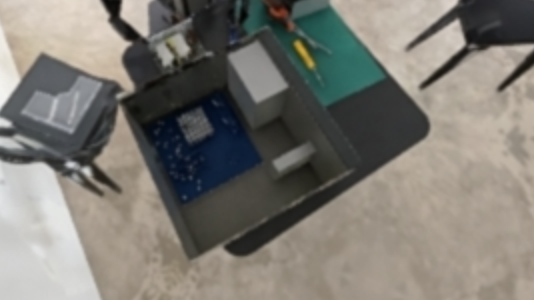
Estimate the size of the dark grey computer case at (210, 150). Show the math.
True size ≈ 44.0 cm
Edge pixels: (153, 179), (317, 97)
Size in pixels = √((317 − 153)² + (179 − 97)²) = 183 px
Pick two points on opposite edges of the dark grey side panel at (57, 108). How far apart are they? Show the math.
True size ≈ 29.5 cm
Edge pixels: (46, 135), (76, 68)
Size in pixels = √((76 − 46)² + (135 − 68)²) = 73 px
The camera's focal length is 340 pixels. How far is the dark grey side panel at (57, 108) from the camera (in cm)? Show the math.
Depth = focal length × true size ÷ size in pixels = 340 × 29.5 ÷ 73 = 137.4 cm
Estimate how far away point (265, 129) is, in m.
0.961
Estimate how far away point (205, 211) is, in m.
0.876
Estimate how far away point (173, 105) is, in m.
0.951
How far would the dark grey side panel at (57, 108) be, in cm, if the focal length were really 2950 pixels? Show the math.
Depth = focal length × true size ÷ size in pixels = 2950 × 29.5 ÷ 73 = 1192.1 cm
